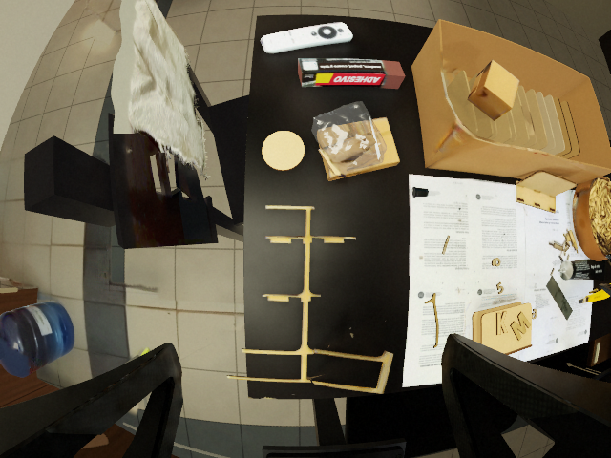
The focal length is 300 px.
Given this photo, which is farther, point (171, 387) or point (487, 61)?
point (487, 61)

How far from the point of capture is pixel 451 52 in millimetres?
356

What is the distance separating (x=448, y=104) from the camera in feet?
0.917

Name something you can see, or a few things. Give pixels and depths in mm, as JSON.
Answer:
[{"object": "printed papers", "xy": [563, 332], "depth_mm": 370}, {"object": "clear plastic bag", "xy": [341, 149], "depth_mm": 324}, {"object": "light tan cube", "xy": [491, 84], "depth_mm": 287}, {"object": "white remote control", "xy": [286, 37], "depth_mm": 391}, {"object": "white printed paper sheets", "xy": [454, 208], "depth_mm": 385}, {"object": "light wooden stand", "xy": [529, 190], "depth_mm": 390}]

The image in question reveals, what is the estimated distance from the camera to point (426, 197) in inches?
15.17

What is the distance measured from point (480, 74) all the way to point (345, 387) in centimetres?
44.3

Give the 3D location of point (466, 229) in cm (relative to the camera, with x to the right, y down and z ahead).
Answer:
(22.8, 0.1, 38.2)

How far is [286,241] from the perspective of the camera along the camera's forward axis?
373 mm

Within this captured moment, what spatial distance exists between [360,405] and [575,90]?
838mm

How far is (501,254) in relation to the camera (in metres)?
0.380

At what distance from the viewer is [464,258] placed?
1.241ft

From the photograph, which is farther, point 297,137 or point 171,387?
point 297,137

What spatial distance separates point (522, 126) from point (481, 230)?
0.552 ft

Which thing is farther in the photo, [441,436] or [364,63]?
[441,436]

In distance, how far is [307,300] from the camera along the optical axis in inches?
14.45

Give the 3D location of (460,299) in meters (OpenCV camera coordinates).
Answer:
(0.217, 0.098, 0.372)

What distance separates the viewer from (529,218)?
1.273 ft

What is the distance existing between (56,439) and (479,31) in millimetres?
496
